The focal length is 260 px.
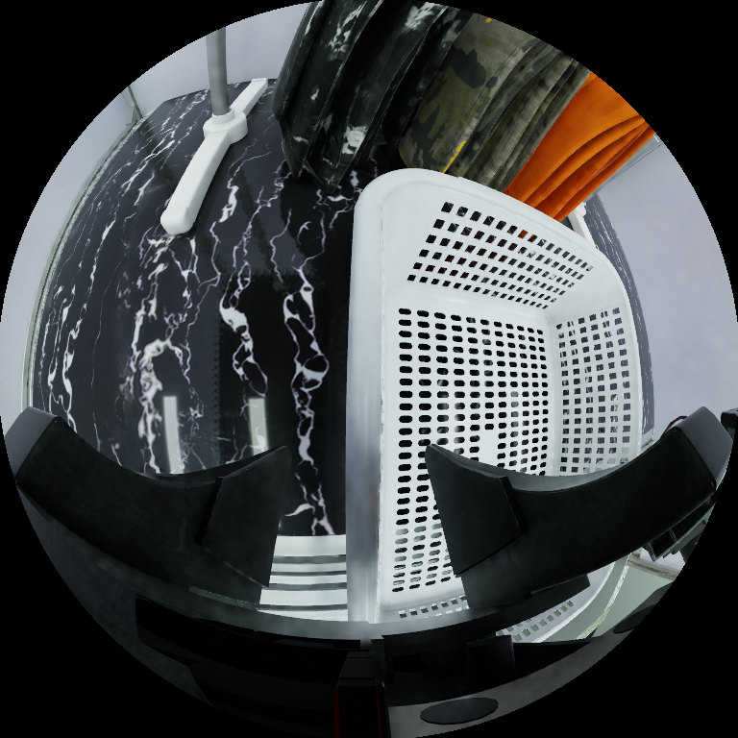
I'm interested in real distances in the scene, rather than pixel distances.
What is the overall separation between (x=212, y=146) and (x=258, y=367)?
26.3 centimetres

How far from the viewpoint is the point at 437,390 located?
0.652 feet

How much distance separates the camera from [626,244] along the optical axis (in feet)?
1.21

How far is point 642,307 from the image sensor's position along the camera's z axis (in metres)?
0.36

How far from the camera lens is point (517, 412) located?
0.22 metres

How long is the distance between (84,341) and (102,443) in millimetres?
106

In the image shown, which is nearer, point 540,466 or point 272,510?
point 272,510

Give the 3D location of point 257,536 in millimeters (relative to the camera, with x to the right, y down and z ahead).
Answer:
(-39, 59, 71)

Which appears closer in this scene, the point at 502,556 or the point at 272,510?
the point at 502,556

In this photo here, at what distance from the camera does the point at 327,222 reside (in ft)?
0.68

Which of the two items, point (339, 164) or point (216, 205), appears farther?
point (216, 205)

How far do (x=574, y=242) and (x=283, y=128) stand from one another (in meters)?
0.27

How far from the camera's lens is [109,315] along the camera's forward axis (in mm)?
153

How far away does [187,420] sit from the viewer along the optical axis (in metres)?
0.16

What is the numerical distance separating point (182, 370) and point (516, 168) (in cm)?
36.8

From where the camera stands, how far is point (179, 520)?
0.04m

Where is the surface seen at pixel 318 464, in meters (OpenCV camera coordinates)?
(-0.038, 0.072, 0.180)
